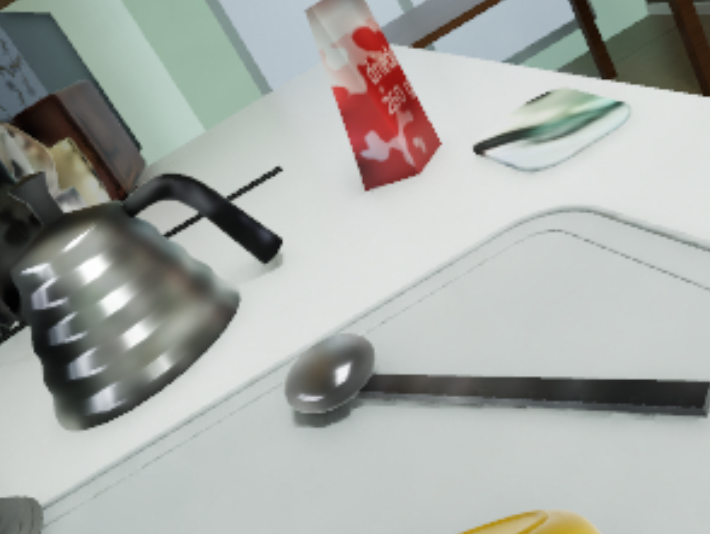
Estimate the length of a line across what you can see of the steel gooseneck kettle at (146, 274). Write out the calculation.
Real size ≈ 18.5 cm
Edge pixels: (22, 313), (277, 234)
Size in the image = √((277 − 22)² + (313 − 234)²) = 267 px
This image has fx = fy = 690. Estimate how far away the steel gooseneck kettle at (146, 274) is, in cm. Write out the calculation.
Distance from the camera = focal length × real size ÷ size in the image = 690 × 18.5 ÷ 267 = 47.8 cm
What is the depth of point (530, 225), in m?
0.375
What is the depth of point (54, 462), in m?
0.441
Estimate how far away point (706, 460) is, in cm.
19.8
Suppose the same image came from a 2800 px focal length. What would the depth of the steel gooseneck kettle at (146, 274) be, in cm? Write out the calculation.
Distance from the camera = focal length × real size ÷ size in the image = 2800 × 18.5 ÷ 267 = 194.0 cm
